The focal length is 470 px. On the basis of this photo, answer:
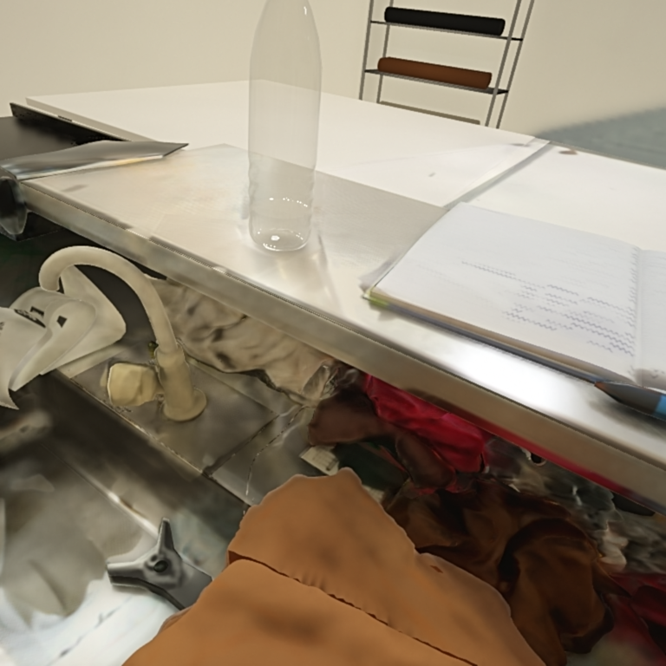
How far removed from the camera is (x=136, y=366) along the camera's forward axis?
51.8 cm

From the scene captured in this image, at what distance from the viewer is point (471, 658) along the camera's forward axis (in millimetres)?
260

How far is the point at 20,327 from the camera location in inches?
21.91

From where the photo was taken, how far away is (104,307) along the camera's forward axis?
0.655m

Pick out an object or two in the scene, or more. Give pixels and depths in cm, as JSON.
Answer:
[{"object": "curved cream tube", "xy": [59, 264], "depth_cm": 46.4}, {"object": "tap knob", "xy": [142, 380], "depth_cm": 51.5}, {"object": "clear plastic bottle", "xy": [297, 95], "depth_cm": 36.4}]

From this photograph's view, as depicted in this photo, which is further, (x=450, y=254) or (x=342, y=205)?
(x=342, y=205)

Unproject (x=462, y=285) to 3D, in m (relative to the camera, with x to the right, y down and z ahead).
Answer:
(0.112, -0.041, 0.403)

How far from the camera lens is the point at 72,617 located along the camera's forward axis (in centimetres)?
47.4

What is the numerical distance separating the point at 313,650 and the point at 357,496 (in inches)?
3.93

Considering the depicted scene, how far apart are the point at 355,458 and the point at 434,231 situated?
0.269 meters

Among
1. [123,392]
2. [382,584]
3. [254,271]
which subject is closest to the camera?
[382,584]

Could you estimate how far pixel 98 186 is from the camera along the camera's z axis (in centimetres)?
54.0

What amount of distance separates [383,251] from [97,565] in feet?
1.515

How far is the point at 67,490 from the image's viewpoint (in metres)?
0.591

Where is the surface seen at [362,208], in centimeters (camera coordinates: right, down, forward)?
(3.5, -15.0, 56.3)

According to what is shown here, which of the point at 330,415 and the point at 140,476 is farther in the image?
the point at 140,476

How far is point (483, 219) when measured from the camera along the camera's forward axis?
1.801ft

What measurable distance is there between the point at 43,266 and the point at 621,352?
0.524m
